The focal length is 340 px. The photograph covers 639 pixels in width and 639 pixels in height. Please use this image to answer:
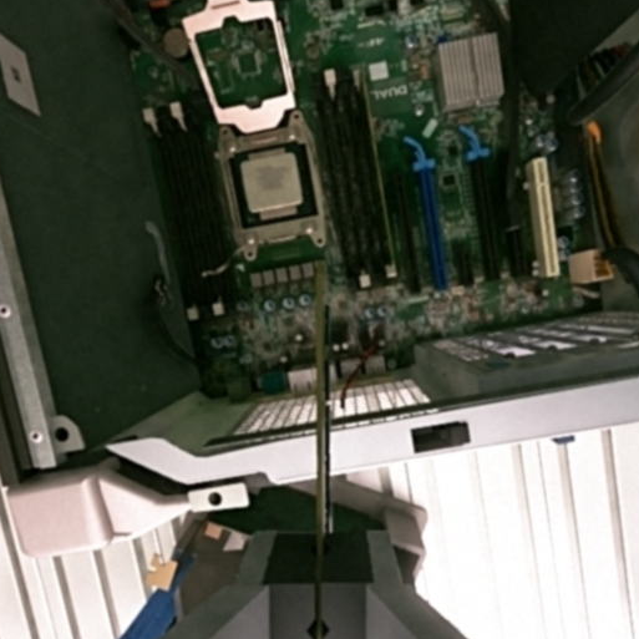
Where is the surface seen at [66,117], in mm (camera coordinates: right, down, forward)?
(-136, -110, 202)

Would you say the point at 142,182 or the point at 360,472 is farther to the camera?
the point at 360,472

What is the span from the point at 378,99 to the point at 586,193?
0.575 feet

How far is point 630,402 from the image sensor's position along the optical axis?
120 mm

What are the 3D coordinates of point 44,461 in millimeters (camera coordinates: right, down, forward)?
(-107, 57, 139)

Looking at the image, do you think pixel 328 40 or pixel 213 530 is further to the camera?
pixel 328 40

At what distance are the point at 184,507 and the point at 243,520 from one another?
0.109 metres

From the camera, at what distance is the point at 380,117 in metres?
0.264

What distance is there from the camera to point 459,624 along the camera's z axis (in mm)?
298

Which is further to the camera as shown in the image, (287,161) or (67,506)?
(287,161)

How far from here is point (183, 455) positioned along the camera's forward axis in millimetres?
136

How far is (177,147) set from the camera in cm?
27.1

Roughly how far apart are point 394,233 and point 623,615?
408 mm

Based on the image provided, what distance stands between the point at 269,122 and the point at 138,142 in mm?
100

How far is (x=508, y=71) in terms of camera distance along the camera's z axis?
23.9cm

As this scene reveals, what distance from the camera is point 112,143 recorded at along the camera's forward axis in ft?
0.788

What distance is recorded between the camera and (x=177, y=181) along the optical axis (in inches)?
11.01
